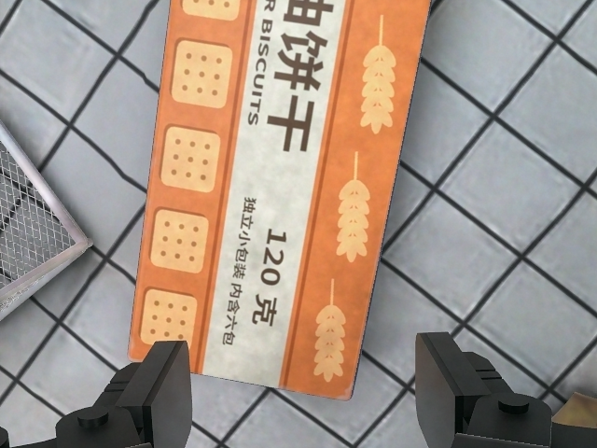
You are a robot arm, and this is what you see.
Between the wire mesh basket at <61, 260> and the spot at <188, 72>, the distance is 0.101 metres.
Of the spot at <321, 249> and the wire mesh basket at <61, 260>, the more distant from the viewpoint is the wire mesh basket at <61, 260>.
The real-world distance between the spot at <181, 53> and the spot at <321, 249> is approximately 0.085 metres.
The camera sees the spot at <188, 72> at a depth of 0.236 metres.
